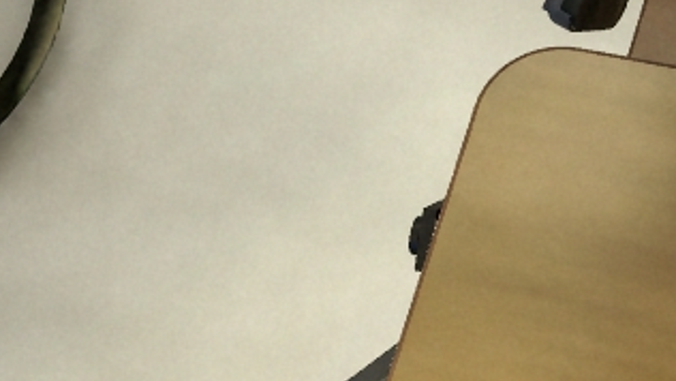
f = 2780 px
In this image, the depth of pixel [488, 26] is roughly 1.6 meters.
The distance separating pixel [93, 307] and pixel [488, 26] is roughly 0.3 meters.
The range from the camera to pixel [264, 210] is 1.5 meters.
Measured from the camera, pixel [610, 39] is 1.6 meters away.
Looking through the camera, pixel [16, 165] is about 1.6 meters away.
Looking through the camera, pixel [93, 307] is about 1.5 meters away.
